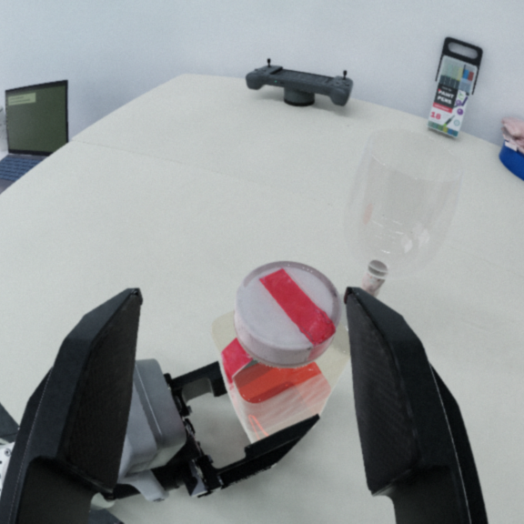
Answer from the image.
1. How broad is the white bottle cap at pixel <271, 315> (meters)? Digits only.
0.04
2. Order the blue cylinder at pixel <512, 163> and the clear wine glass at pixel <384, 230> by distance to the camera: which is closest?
clear wine glass
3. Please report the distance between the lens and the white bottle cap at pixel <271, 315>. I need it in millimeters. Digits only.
112
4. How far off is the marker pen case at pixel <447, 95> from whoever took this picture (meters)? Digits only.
0.49
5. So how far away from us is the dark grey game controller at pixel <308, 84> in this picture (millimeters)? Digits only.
552
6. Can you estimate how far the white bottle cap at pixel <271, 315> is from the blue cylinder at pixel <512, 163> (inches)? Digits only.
24
